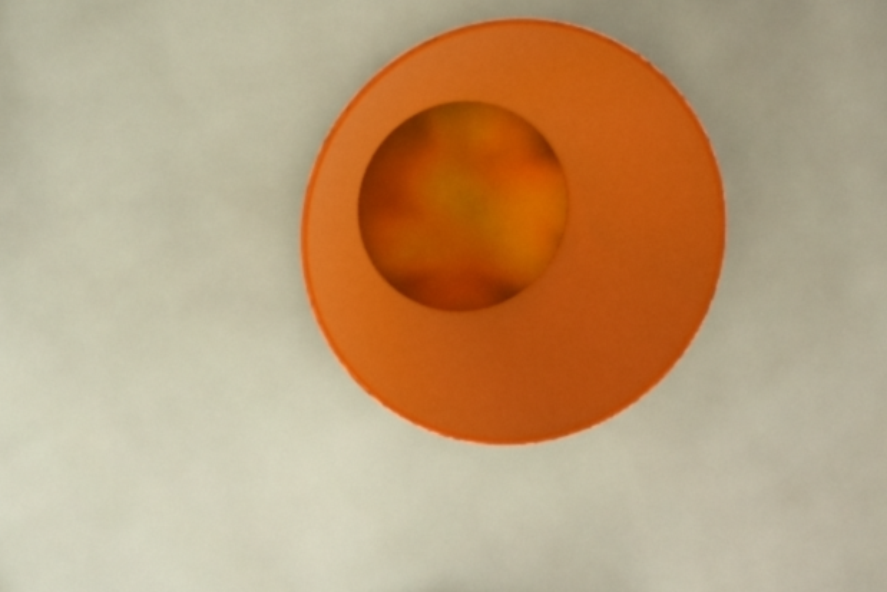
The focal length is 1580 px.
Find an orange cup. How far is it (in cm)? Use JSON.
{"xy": [444, 260], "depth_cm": 37.0}
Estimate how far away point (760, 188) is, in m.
0.367
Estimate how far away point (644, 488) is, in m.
0.384
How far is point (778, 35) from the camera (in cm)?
35.9
